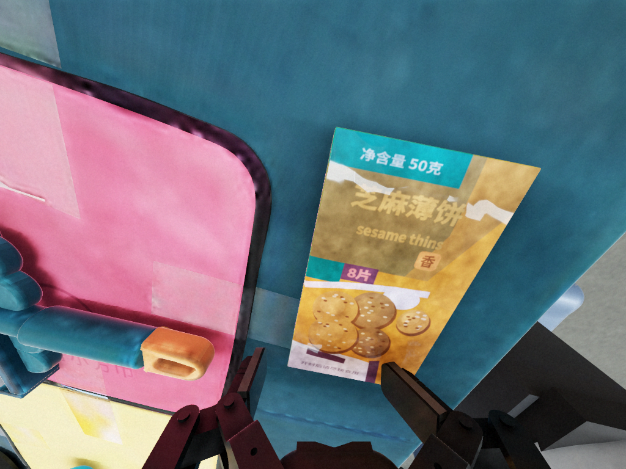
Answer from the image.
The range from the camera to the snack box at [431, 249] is 3.6 inches.
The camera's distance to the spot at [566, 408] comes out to 5.9 inches.
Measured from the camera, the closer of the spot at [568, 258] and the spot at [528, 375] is the spot at [568, 258].
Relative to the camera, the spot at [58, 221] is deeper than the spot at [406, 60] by 1.6 inches.
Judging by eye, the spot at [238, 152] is 4.0 inches from the camera.
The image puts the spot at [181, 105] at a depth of 3.9 inches.
